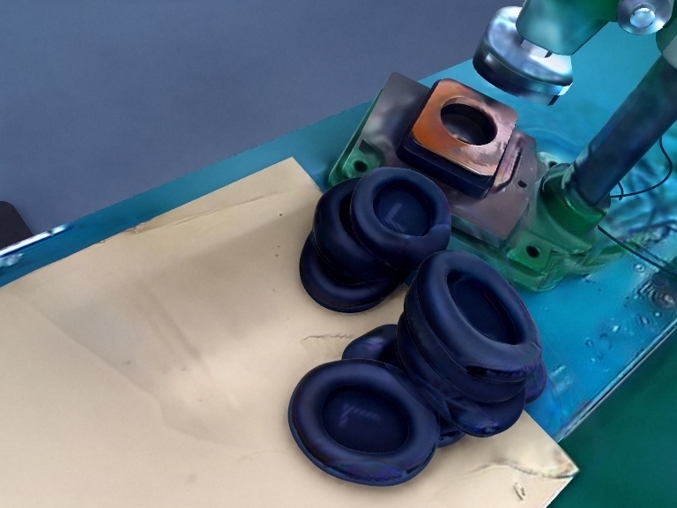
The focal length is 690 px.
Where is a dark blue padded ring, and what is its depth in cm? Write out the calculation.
Location: (345, 430)
Endpoints: (289, 402), (438, 440)
Size in the image = sqrt((438 - 289)^2 + (440 - 402)^2) = 154 px
Real size ≈ 9.9 cm
Depth = focal length * real size / size in the image = 690 * 9.9 / 154 = 44.4 cm
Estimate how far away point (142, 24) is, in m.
1.724
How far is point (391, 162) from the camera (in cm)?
58.0
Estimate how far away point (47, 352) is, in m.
0.444
